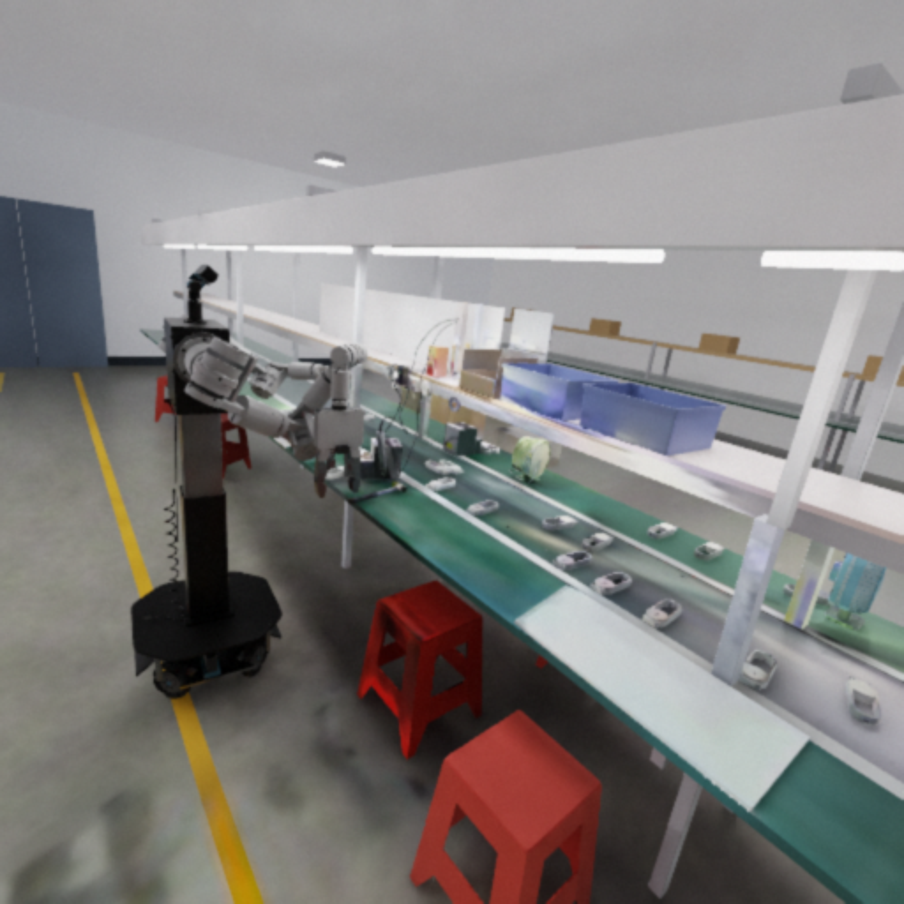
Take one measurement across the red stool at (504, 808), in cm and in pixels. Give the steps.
Real span ≈ 42.6 cm
Edges: (432, 801), (598, 818)
Span in pixels = √((598 − 432)² + (818 − 801)²) = 167 px
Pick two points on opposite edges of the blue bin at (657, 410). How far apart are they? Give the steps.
Real span ≈ 38.4 cm
Edges: (583, 403), (714, 434)
Span in pixels = √((714 − 583)² + (434 − 403)²) = 135 px
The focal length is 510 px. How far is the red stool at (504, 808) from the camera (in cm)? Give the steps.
Distance = focal length × real span / span in pixels = 510 × 42.6 / 167 = 130.1 cm
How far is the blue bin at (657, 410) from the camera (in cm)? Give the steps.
Distance = focal length × real span / span in pixels = 510 × 38.4 / 135 = 145.1 cm
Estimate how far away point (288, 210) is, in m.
2.439
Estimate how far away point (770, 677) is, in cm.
126.8
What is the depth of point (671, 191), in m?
0.979
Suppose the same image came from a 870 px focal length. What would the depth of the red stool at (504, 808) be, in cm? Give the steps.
Distance = focal length × real span / span in pixels = 870 × 42.6 / 167 = 221.9 cm
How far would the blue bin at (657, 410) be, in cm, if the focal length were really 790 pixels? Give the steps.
Distance = focal length × real span / span in pixels = 790 × 38.4 / 135 = 224.7 cm
